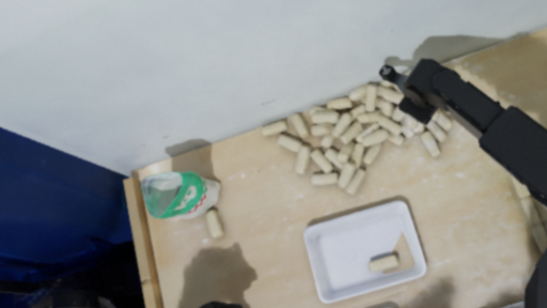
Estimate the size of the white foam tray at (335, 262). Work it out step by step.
True size ≈ 24.4 cm
Edges: (310, 266), (417, 236)
Size in pixels = √((417 - 310)² + (266 - 236)²) = 111 px
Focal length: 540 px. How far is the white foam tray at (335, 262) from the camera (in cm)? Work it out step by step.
Depth = focal length × true size / size in pixels = 540 × 24.4 / 111 = 118.7 cm
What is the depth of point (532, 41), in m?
1.281
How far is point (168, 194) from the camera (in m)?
1.237
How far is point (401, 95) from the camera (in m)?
1.249
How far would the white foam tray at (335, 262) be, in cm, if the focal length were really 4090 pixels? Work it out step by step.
Depth = focal length × true size / size in pixels = 4090 × 24.4 / 111 = 899.1 cm
